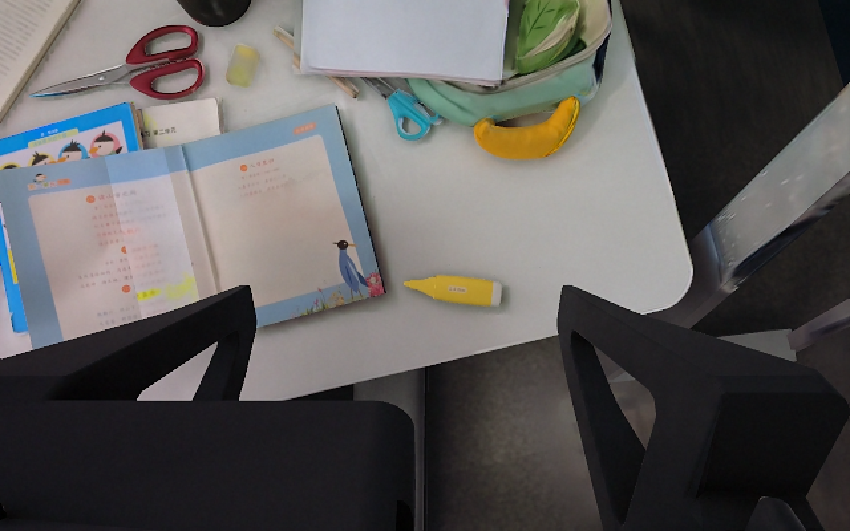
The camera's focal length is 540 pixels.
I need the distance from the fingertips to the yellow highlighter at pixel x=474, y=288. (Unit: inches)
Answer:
About 15.7 inches.
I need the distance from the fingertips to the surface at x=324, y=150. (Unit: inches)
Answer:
About 17.3 inches.
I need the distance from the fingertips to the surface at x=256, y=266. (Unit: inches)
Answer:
About 17.2 inches.
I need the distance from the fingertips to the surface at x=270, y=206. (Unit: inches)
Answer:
About 17.4 inches.
